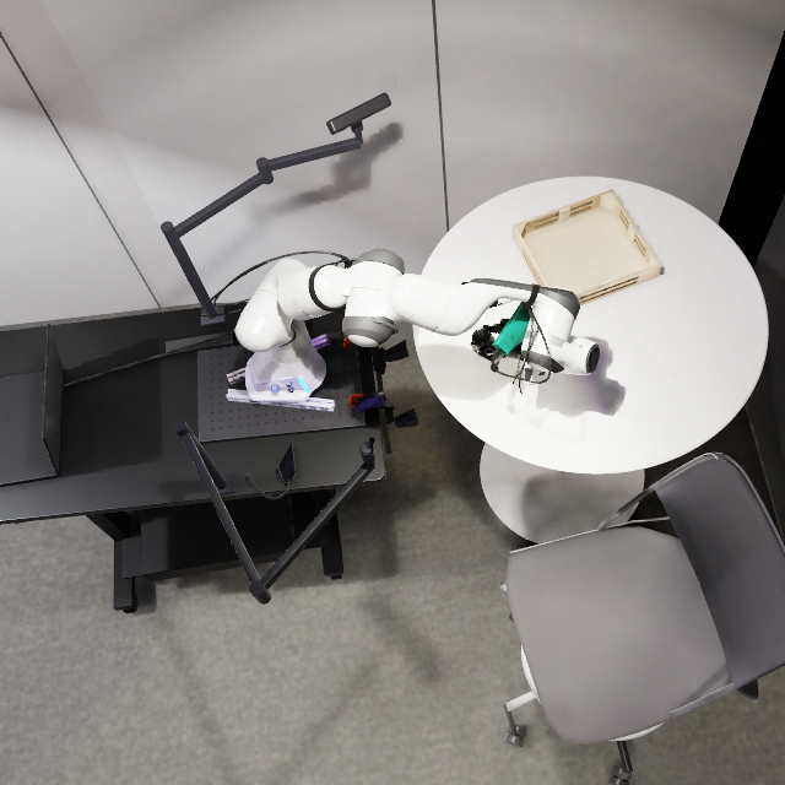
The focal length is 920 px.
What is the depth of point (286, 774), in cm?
297.1
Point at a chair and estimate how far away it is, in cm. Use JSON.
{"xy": [718, 605], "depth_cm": 208.2}
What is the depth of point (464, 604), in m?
3.167
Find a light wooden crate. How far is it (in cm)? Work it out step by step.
Position in the image: (578, 233)
Edge pixels: (531, 271), (638, 231)
Apparent size = √((638 − 531)² + (271 − 231)²) = 114 px
Actual size ≈ 30.8 cm
Depth = focal length × actual size / apparent size = 920 × 30.8 / 114 = 248.6 cm
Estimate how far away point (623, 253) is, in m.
2.485
